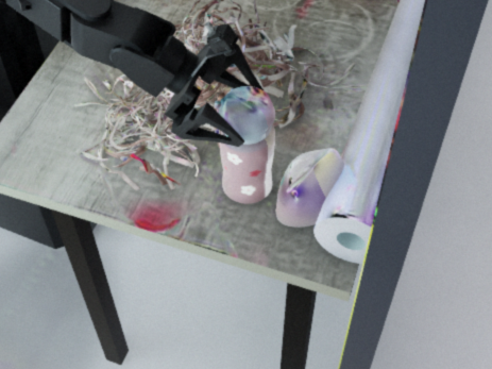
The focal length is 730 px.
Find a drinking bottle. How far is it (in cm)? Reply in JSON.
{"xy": [242, 165], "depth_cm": 97.6}
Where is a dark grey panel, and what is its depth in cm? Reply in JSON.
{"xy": [448, 13], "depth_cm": 57.1}
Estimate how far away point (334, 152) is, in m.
0.961
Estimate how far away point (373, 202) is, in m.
0.925
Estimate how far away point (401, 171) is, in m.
0.731
